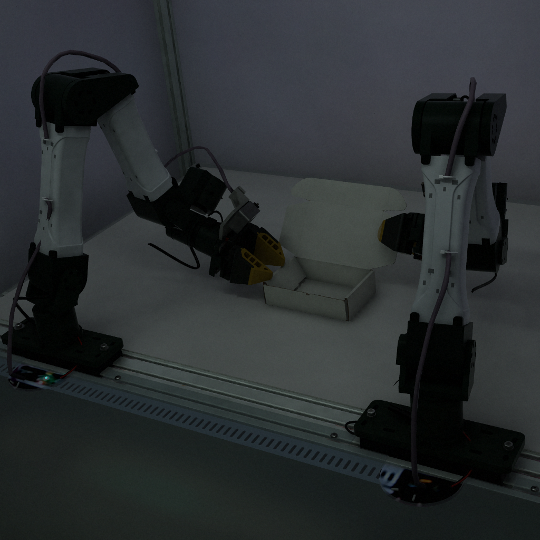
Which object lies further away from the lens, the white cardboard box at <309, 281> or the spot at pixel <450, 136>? the white cardboard box at <309, 281>
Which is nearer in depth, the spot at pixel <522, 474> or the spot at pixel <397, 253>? the spot at pixel <522, 474>
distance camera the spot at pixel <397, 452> 1.12 meters
